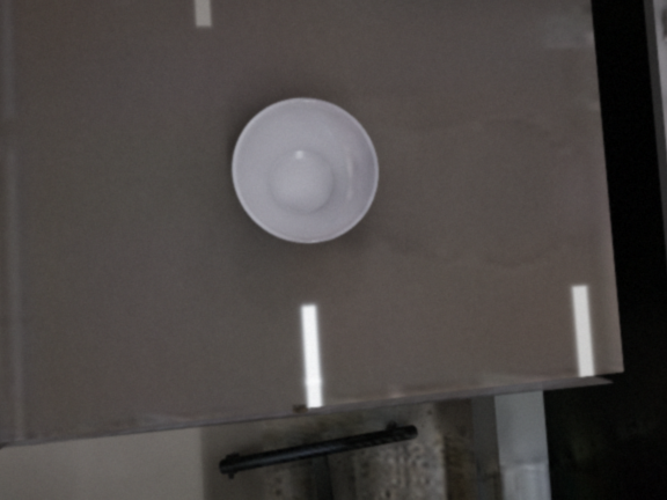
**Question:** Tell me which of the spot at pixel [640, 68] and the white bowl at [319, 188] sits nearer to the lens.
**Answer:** the white bowl at [319, 188]

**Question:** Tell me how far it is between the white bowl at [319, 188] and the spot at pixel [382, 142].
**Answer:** 8.5 centimetres

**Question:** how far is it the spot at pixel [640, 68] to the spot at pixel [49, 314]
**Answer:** 79.1 centimetres

